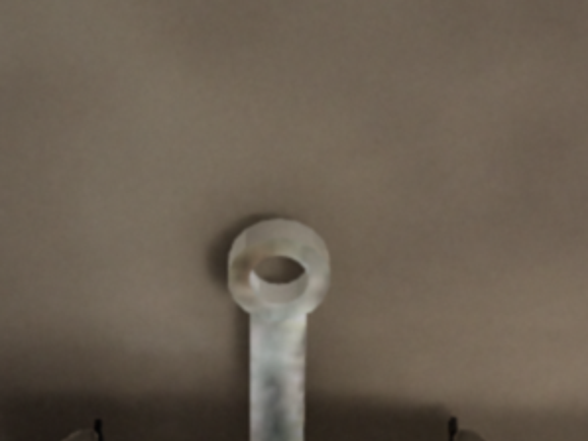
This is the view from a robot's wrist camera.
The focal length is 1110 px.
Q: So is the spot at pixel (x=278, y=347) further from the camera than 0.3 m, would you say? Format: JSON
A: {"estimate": false}
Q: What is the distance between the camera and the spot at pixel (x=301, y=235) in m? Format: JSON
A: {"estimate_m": 0.132}
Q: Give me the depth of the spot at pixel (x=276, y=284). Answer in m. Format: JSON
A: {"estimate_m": 0.139}
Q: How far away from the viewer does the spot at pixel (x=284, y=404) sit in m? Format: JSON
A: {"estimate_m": 0.146}
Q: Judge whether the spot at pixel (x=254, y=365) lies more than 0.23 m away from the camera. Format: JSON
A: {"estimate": false}
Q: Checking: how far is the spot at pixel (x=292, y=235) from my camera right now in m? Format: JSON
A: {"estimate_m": 0.131}
